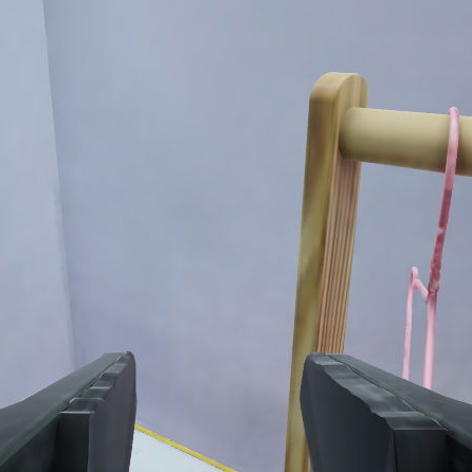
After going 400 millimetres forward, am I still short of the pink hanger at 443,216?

no

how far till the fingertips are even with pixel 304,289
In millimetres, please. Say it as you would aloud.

one hundred eighty-six millimetres

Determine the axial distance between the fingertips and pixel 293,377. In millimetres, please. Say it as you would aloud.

one hundred sixty-six millimetres

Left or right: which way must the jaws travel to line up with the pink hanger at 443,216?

right

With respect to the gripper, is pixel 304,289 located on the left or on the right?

right

